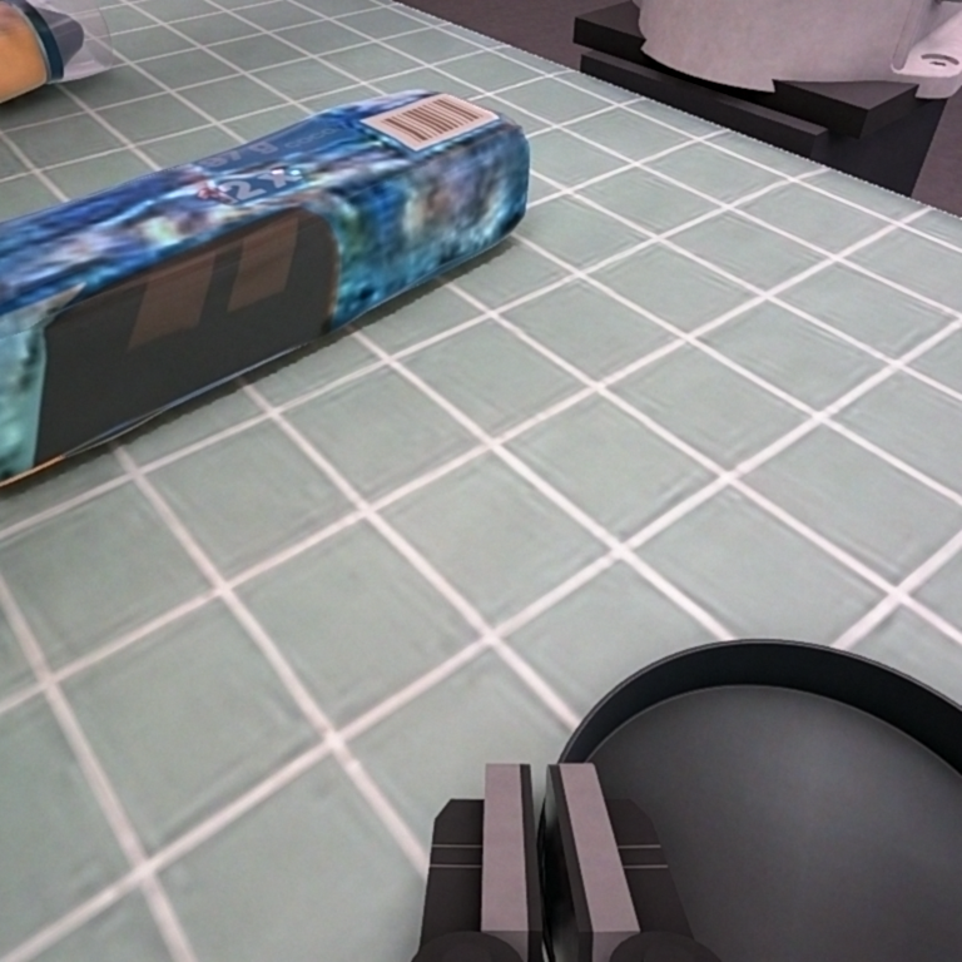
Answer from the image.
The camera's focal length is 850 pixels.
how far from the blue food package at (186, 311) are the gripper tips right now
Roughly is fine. 15cm
